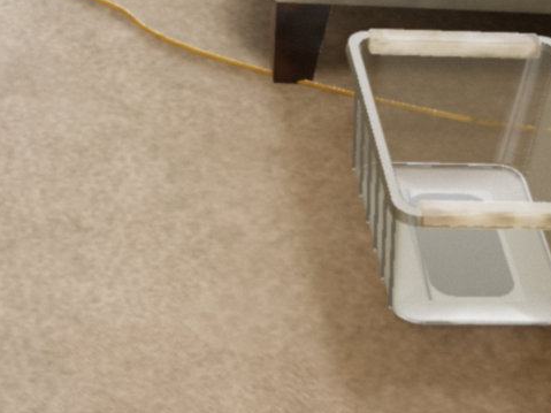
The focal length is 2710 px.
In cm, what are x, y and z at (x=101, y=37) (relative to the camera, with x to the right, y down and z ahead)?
(-20.1, -19.6, 314.7)

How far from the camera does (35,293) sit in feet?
9.034

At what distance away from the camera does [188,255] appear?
283.3 cm

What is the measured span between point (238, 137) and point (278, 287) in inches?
10.48

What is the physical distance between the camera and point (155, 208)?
2.893m

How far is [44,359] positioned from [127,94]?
0.478 m

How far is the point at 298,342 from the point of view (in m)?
2.739

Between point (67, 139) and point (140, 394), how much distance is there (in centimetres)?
42.7

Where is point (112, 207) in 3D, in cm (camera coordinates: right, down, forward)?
(-17.4, 0.1, 288.5)

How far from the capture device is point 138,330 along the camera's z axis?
2.725 metres

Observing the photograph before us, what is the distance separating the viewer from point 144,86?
307.5 cm

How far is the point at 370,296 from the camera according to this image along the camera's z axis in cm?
281.3

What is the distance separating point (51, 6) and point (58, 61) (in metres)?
0.116

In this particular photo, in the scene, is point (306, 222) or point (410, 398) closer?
point (410, 398)

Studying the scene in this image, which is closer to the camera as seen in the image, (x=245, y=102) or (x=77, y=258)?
(x=77, y=258)

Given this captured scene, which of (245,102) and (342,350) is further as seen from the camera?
(245,102)

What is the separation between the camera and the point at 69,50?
10.230ft

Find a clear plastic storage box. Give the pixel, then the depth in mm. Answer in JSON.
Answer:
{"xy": [504, 134], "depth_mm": 3002}
